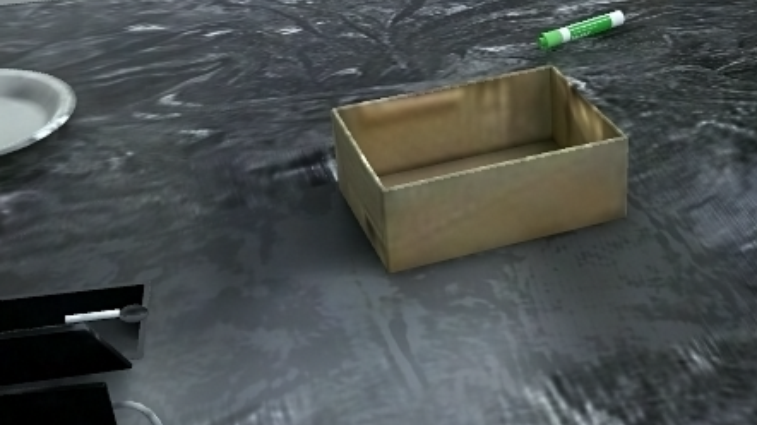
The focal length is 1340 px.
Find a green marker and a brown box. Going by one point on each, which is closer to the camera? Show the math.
Green marker: pixel (569, 33), depth ≈ 156.0 cm
Brown box: pixel (473, 173), depth ≈ 114.4 cm
Comparison: 114.4 < 156.0
Closer to the camera: brown box
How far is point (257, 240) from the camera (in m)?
1.220
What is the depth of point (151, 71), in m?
1.559
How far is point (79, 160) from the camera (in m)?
1.375
